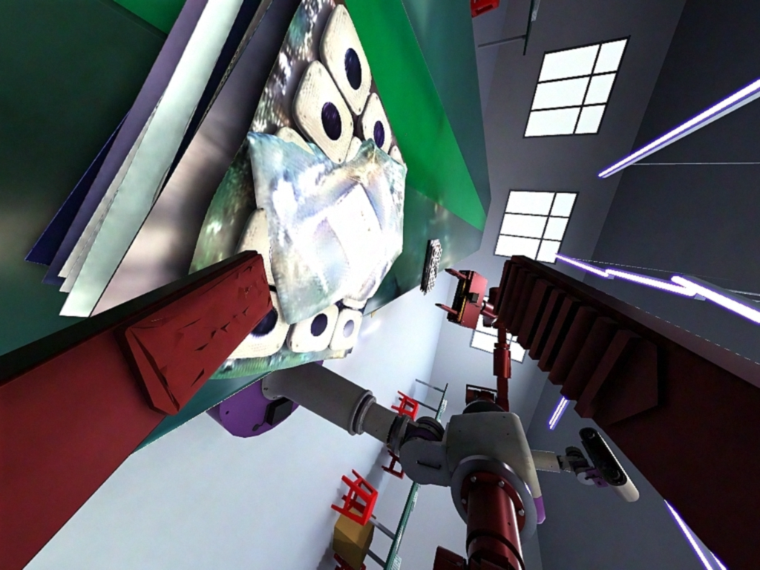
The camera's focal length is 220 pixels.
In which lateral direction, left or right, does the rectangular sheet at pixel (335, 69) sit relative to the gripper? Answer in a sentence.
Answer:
The answer is left.
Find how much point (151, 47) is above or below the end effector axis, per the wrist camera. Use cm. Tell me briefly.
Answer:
Target offset 12.3 centimeters up.
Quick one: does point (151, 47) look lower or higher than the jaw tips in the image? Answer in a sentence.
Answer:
In the image, point (151, 47) appears higher than the jaw tips.
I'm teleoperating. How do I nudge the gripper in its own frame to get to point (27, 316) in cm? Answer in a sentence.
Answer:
That's 22.8 centimeters to the left, 4.5 centimeters down and 4.4 centimeters forward.
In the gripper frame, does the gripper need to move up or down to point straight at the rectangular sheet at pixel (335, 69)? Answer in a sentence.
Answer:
In the gripper's own frame, pointing straight at the rectangular sheet at pixel (335, 69) requires the gripper to move up.
